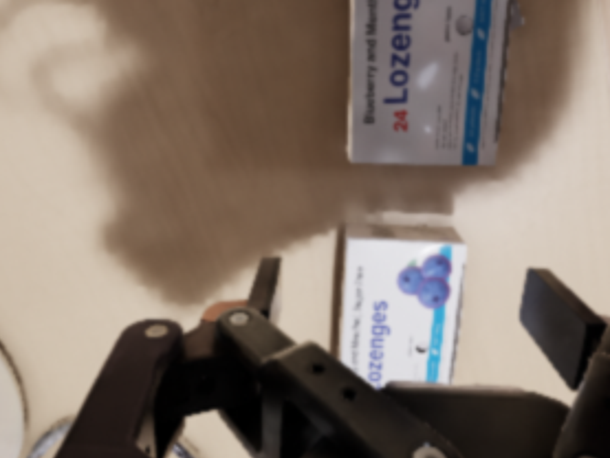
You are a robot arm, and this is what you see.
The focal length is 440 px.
Which of these two is further from the camera: the small white box at (x=432, y=75), point (x=135, y=351)?

Looks like the small white box at (x=432, y=75).

Which of these two is further from the camera: point (x=527, y=100), point (x=472, y=93)?

Looks like point (x=527, y=100).

Which of these two is further from the camera: point (x=536, y=201), point (x=133, y=404)?

Looks like point (x=536, y=201).

Which of these two is further from the camera: point (x=589, y=450), point (x=406, y=276)?

Looks like point (x=406, y=276).

